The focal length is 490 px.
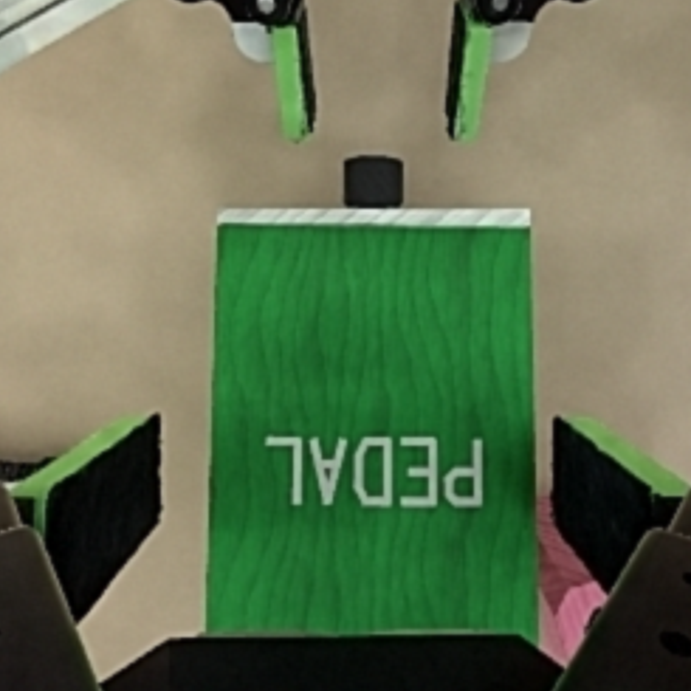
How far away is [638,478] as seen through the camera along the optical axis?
79mm

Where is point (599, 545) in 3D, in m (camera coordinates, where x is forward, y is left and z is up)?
(0.092, -0.044, -0.031)

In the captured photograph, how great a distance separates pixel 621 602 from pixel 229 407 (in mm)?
89

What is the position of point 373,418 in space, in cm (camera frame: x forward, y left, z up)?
(11.7, -0.7, -1.2)

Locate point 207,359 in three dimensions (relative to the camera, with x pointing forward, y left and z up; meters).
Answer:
(0.223, 0.058, 0.002)

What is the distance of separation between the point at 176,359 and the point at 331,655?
189mm

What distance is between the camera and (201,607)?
0.24 m

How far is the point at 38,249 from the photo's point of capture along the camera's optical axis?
21.8 centimetres

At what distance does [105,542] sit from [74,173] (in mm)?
178

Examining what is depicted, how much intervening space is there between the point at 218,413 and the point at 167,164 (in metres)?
0.14

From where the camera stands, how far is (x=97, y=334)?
22.4 centimetres

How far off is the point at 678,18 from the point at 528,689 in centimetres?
26.1

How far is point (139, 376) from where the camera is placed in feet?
0.74

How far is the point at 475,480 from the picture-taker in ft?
0.39

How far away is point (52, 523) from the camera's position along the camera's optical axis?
0.08 metres

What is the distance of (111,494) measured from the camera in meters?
0.10

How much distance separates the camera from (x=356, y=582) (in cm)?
12.4

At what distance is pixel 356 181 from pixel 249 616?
0.402 ft
